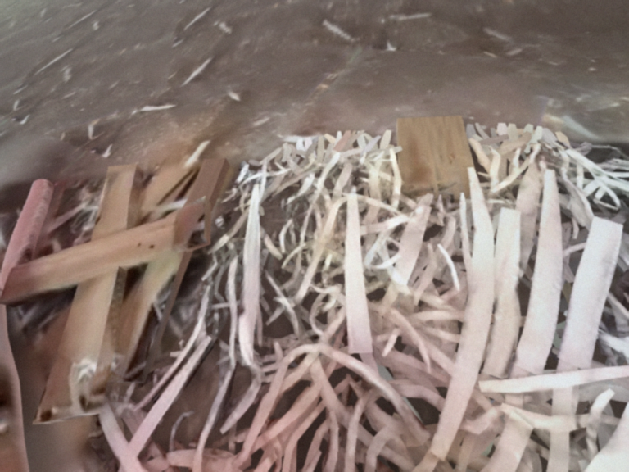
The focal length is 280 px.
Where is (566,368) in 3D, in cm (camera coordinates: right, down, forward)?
(14.1, 7.4, 15.5)

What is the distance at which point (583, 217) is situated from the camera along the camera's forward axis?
0.200 metres

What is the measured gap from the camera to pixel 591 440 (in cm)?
13.9

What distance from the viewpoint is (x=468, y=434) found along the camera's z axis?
15.1 cm

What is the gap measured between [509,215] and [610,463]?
0.141 meters

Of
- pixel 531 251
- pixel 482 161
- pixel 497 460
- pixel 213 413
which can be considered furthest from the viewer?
pixel 482 161

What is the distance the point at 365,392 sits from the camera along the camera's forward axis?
164 millimetres

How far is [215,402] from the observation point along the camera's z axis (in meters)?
0.175

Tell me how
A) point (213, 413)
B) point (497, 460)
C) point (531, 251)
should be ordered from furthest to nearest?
point (531, 251) > point (213, 413) > point (497, 460)

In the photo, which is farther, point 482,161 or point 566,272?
point 482,161

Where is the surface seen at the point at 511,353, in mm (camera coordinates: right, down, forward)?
(113, 68, 160)

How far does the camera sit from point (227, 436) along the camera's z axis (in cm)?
17.0

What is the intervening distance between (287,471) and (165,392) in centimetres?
9.5

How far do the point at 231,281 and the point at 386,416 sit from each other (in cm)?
13.5

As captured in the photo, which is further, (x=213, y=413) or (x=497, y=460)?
(x=213, y=413)

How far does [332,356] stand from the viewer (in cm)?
17.1

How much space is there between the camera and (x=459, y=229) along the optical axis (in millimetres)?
213

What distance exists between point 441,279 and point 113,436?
0.797 feet

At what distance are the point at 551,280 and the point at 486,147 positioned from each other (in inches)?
5.49

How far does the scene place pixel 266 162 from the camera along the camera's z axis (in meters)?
0.288

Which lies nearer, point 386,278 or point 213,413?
point 213,413

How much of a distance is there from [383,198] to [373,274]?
0.070m

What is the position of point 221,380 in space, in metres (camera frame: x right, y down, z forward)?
(-0.062, 0.097, 0.186)
